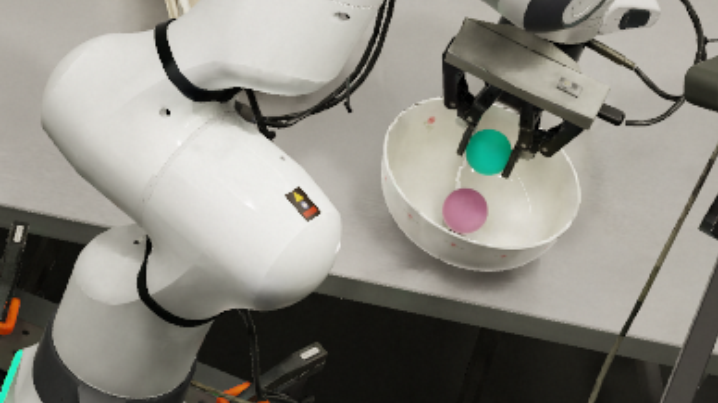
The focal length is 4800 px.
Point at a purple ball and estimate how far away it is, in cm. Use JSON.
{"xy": [456, 211], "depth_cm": 410.1}
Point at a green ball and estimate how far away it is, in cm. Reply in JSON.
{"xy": [496, 146], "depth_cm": 408.4}
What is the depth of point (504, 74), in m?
3.922
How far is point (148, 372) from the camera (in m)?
3.601
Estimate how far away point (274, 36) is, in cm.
342.3
